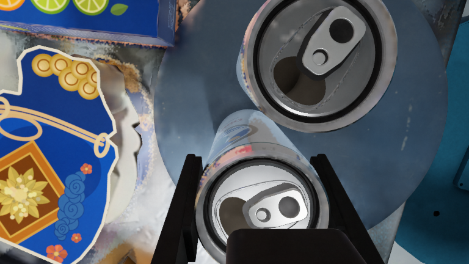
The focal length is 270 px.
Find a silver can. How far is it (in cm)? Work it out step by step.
Position in the image: (353, 42)
Edges: (236, 66), (396, 66)
Span in the image = 396 - 236 = 160 px
Physical span ≈ 5.4 cm
Depth = focal length * physical span / span in the image = 270 * 5.4 / 160 = 9.1 cm
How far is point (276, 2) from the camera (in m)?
0.089
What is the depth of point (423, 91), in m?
0.226
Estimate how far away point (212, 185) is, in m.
0.106
